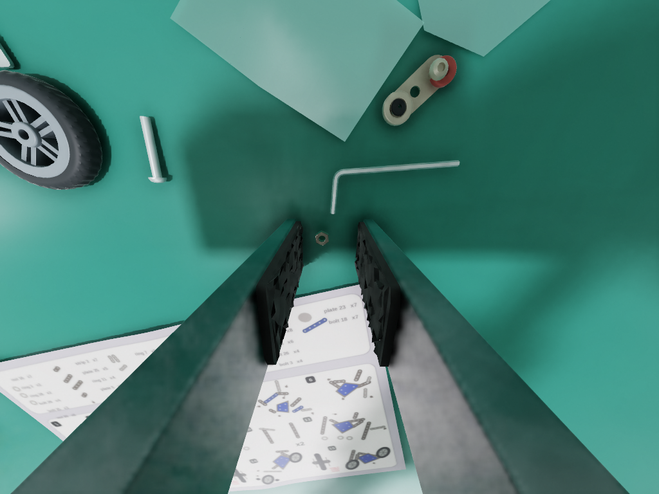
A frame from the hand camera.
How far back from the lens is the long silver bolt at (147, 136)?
7.4 centimetres
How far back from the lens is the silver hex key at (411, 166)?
7.8 centimetres
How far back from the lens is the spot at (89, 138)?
7.2 centimetres
